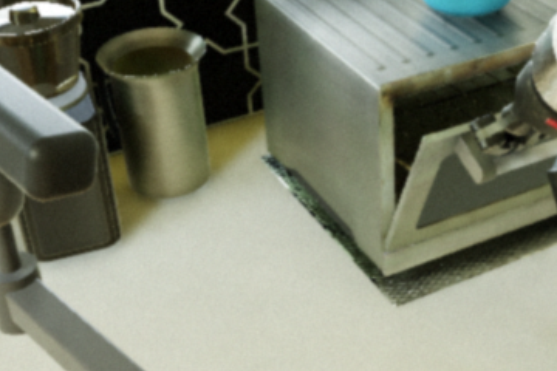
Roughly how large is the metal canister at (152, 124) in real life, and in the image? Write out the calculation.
Actual size ≈ 21.3 cm
Edges: (149, 28), (156, 199)
Apparent size = √((156 − 149)² + (199 − 28)²) = 171 px
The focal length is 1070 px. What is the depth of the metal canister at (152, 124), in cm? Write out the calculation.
Depth = focal length × actual size / apparent size = 1070 × 21.3 / 171 = 133.3 cm
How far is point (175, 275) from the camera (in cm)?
120.1
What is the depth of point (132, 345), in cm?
110.5
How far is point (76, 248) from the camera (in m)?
1.224
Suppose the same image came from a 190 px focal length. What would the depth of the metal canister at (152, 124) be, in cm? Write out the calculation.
Depth = focal length × actual size / apparent size = 190 × 21.3 / 171 = 23.7 cm
